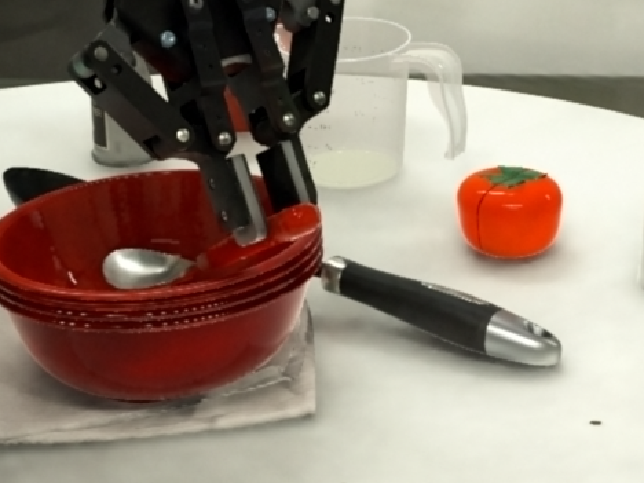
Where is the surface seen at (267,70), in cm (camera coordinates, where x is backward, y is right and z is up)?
(-77.6, -2.3, 7.2)

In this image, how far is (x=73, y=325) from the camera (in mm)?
822

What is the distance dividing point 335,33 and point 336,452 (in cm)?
18.9

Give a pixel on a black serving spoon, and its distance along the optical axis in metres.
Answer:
(344, 278), 0.934 metres

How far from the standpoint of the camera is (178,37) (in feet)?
2.51

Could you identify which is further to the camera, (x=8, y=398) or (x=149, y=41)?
(x=8, y=398)

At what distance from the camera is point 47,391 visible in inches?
34.90

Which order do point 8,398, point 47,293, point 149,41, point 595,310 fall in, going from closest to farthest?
1. point 149,41
2. point 47,293
3. point 8,398
4. point 595,310

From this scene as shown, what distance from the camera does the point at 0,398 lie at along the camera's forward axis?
2.886 ft

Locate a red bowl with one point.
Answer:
(264, 280)

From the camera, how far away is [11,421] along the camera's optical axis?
859mm

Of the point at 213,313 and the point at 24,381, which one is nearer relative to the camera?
the point at 213,313

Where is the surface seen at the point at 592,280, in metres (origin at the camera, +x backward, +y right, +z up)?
(-0.984, 0.144, -0.020)

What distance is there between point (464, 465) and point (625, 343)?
0.14 metres

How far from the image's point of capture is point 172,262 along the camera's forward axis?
0.91 meters

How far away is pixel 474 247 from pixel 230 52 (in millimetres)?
280

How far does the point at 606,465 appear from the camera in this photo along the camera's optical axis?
81.7cm

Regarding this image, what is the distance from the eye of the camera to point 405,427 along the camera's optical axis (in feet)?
2.80

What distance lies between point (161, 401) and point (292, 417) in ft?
0.21
